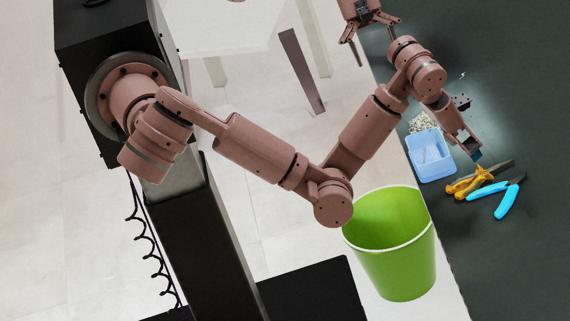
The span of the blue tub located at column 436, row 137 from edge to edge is 0.07 m.
